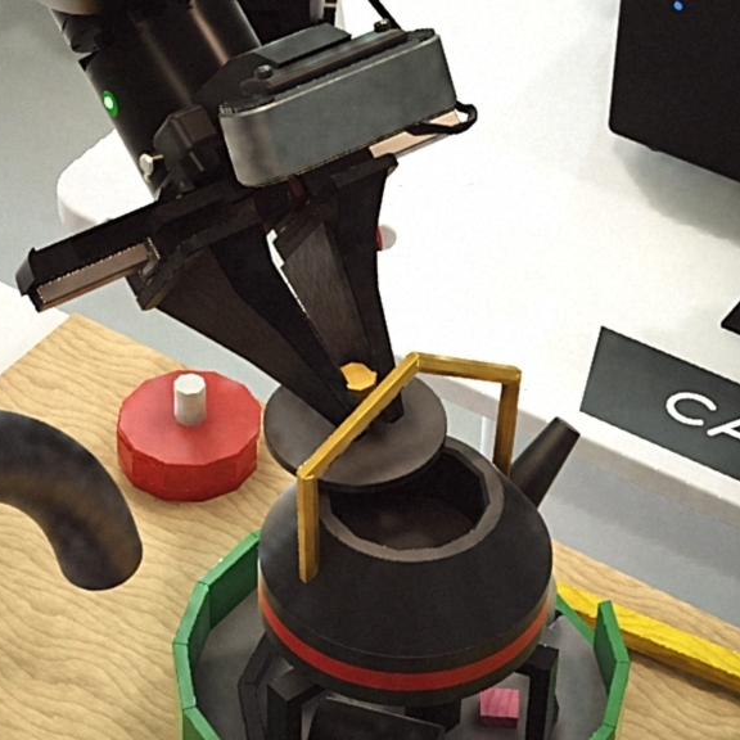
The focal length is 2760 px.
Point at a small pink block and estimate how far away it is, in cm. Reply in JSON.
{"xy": [495, 704], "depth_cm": 98.9}
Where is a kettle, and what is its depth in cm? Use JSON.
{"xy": [357, 581], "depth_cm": 89.9}
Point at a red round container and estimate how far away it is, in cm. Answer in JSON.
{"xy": [208, 483], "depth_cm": 113.2}
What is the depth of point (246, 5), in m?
1.28
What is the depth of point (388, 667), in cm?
90.2
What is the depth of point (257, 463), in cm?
115.6
